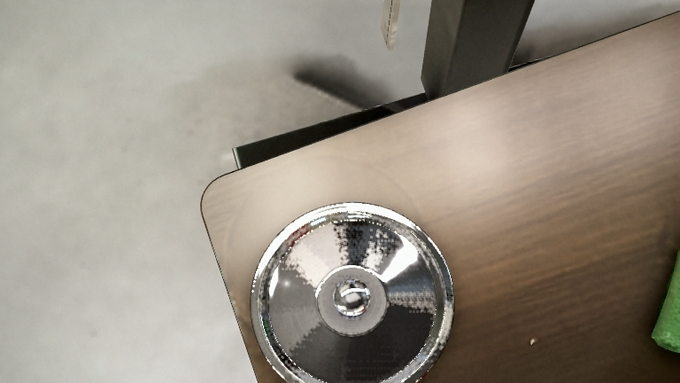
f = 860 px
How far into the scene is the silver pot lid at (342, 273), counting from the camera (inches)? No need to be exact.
16 inches
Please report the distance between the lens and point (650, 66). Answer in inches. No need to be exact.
18 inches
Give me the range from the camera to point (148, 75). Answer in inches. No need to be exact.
49 inches
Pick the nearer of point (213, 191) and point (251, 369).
point (213, 191)
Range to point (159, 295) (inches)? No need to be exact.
45 inches
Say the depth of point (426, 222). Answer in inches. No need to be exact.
17 inches
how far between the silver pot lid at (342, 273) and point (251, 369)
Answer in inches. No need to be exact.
29 inches
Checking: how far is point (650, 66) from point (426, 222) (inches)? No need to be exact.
6 inches
